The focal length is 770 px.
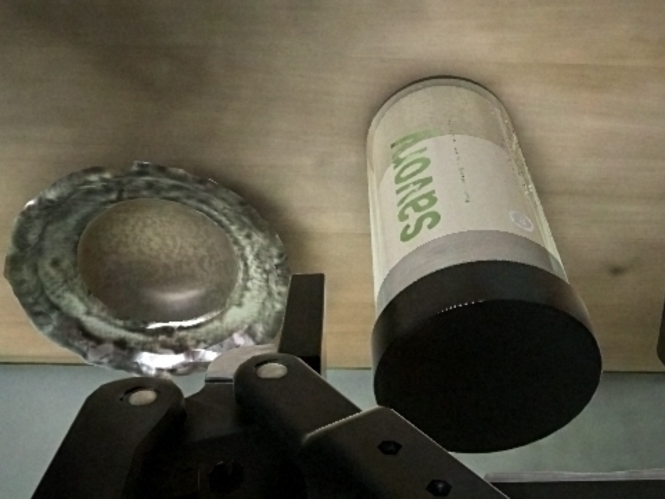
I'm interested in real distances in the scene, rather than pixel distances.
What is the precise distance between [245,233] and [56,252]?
0.063 meters

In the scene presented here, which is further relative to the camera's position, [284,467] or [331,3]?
[331,3]

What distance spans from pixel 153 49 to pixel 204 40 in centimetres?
1.6

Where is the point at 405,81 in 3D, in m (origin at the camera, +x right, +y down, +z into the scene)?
(0.023, -0.052, 0.237)

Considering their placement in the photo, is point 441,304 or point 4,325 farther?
point 4,325

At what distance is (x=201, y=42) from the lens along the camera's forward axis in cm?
23.0

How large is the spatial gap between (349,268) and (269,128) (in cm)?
6.4

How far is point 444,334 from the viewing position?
0.157m

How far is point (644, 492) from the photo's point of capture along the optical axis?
0.094 metres

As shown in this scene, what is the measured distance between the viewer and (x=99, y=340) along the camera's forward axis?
0.916 feet

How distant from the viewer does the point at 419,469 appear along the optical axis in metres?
0.088

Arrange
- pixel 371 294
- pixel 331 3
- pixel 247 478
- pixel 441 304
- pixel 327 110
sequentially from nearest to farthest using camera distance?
1. pixel 247 478
2. pixel 441 304
3. pixel 331 3
4. pixel 327 110
5. pixel 371 294

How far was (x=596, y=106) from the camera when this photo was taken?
24.2cm

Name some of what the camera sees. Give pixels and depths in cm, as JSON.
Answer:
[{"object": "dish", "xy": [186, 276], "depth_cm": 28.4}]

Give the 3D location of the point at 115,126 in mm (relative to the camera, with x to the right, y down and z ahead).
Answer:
(-69, -39, 248)

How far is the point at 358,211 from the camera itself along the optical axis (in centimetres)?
26.8

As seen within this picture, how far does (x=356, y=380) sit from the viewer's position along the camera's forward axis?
323 millimetres

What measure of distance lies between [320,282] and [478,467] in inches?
6.58
